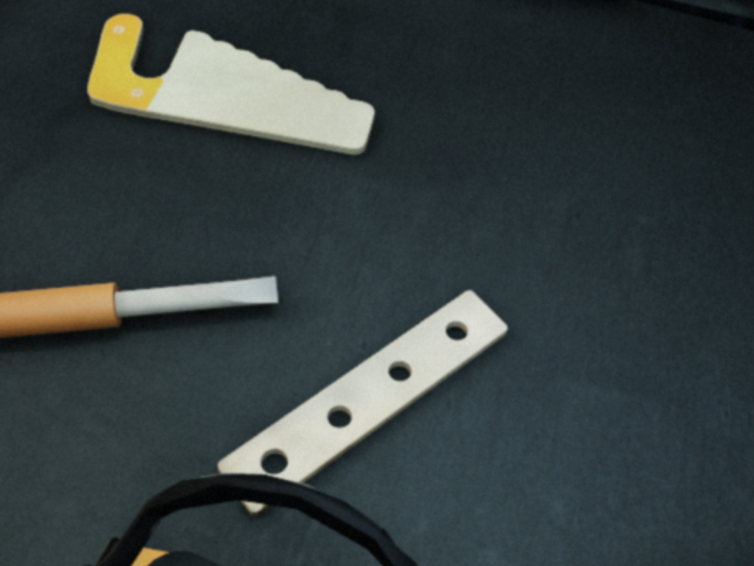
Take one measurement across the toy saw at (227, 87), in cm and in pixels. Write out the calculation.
Real span ≈ 16.8 cm
Endpoints: (96, 55), (372, 124)
Span in the image = sqrt((372 - 96)^2 + (124 - 55)^2) = 284 px
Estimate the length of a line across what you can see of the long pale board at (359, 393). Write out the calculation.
Real span ≈ 3.0 cm
Endpoints: (346, 373), (381, 425)
Span in the image = sqrt((381 - 346)^2 + (425 - 373)^2) = 63 px
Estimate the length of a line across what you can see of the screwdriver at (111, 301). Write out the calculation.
Real span ≈ 2.0 cm
Endpoints: (110, 283), (114, 327)
Span in the image = sqrt((114 - 110)^2 + (327 - 283)^2) = 44 px
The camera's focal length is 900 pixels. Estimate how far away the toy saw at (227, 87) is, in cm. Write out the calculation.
Distance from the camera = focal length * real span / span in the image = 900 * 16.8 / 284 = 53.2 cm
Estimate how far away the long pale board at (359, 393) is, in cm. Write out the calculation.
Distance from the camera = focal length * real span / span in the image = 900 * 3.0 / 63 = 42.9 cm
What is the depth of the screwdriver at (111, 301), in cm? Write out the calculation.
Distance from the camera = focal length * real span / span in the image = 900 * 2.0 / 44 = 40.9 cm
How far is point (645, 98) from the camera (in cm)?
53.5
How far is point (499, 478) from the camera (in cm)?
39.7
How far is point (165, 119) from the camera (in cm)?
50.4
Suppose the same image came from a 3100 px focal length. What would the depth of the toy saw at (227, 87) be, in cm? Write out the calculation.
Distance from the camera = focal length * real span / span in the image = 3100 * 16.8 / 284 = 183.4 cm
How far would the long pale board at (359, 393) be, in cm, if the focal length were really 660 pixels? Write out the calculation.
Distance from the camera = focal length * real span / span in the image = 660 * 3.0 / 63 = 31.4 cm
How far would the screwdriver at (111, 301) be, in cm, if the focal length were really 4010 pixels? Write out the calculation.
Distance from the camera = focal length * real span / span in the image = 4010 * 2.0 / 44 = 182.3 cm
